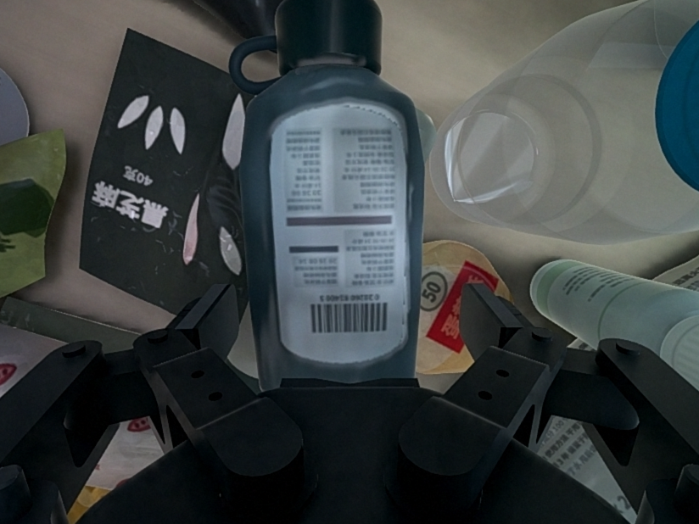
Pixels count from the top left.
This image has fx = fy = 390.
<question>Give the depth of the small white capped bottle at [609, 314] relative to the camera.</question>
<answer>Somewhere near 144mm.</answer>
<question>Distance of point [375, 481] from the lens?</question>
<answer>It's about 61mm away.</answer>
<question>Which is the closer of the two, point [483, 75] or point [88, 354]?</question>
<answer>That's point [88, 354].</answer>
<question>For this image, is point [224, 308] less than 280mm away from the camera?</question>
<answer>Yes</answer>
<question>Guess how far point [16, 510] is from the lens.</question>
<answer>The depth is 61mm.</answer>
